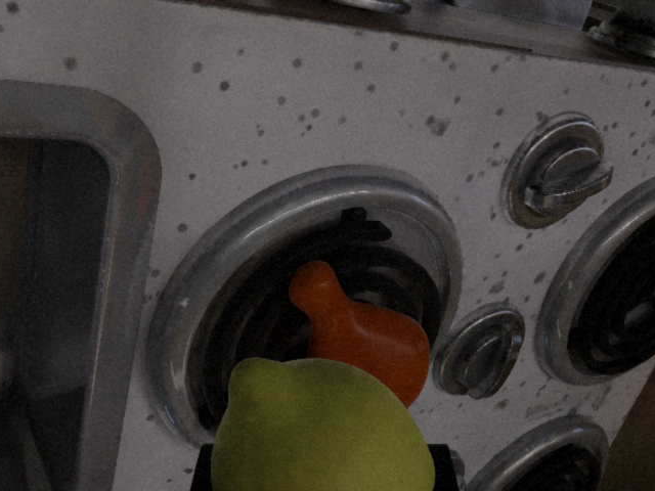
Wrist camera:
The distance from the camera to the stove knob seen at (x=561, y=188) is 28.2 cm.
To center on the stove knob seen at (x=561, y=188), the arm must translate right.
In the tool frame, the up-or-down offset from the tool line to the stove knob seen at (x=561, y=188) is 0.1 cm up.
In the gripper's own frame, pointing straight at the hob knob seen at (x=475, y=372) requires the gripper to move down.
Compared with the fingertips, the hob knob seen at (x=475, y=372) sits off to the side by 7.0 cm right.
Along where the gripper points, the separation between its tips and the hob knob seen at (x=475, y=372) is 16.1 cm.
